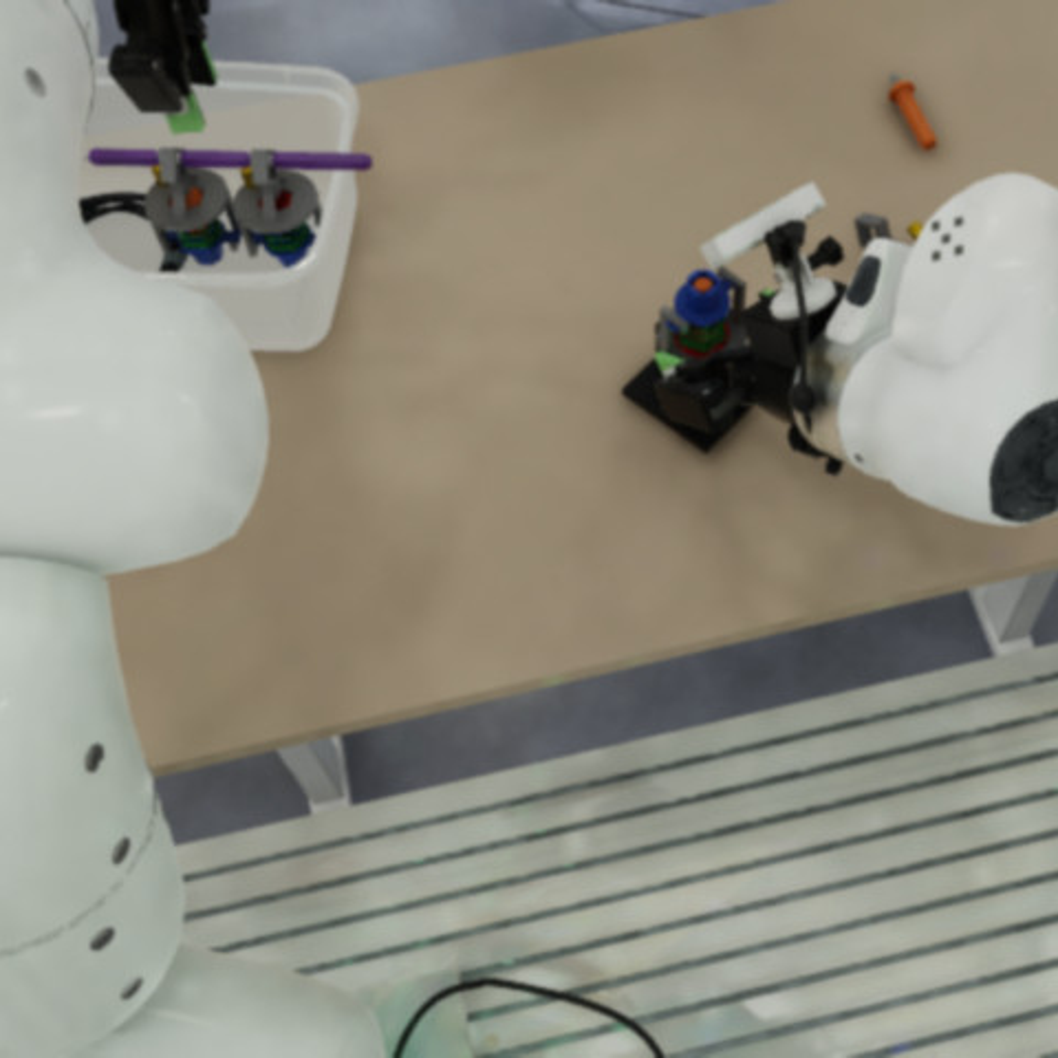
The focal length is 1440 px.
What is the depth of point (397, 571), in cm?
103.4
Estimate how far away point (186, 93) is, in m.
0.96
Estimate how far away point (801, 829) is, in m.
1.07
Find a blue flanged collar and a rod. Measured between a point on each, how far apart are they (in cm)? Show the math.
Blue flanged collar: pixel (695, 303), depth: about 98.9 cm
Rod: pixel (360, 159), depth: about 105.3 cm
Difference across the image: about 26.8 cm
Depth difference = 105.3 - 98.9 = 6.4 cm
Straight-line distance = sqrt(difference across the image^2 + depth difference^2) = sqrt(26.8^2 + 6.4^2) = 27.6 cm
